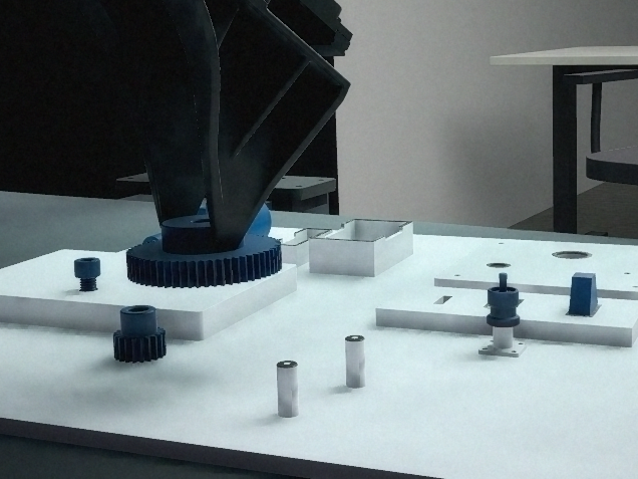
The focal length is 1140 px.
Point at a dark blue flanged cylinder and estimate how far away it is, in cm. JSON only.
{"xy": [503, 310], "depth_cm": 47.5}
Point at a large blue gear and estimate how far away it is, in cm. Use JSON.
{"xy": [174, 266], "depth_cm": 43.0}
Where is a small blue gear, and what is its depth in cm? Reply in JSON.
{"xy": [135, 330], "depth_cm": 47.9}
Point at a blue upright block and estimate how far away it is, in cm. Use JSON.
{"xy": [585, 295], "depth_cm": 50.3}
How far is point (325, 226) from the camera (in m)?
0.831
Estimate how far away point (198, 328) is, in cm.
50.9
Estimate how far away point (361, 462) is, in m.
0.364
